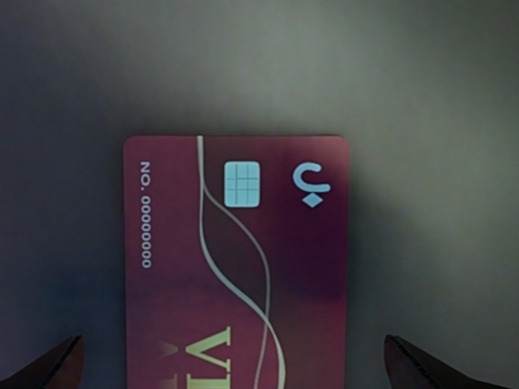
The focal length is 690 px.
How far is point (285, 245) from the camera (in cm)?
16.8
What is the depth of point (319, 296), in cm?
17.0
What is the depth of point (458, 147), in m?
0.17
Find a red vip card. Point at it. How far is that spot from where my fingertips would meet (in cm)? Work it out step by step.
Where the fingertips would meet: pixel (233, 343), depth ≈ 15.0 cm
Red vip card: pixel (226, 241), depth ≈ 16.8 cm
Forward = object depth - fingertip depth = 16.8 - 15.0 = 1.8 cm
Right of the fingertips ≈ -0.1 cm
Down from the fingertips ≈ -1.8 cm
Total distance = sqrt(forward^2 + right^2 + down^2) = sqrt(1.8^2 + (-0.1)^2 + (-1.8)^2) = 2.5 cm
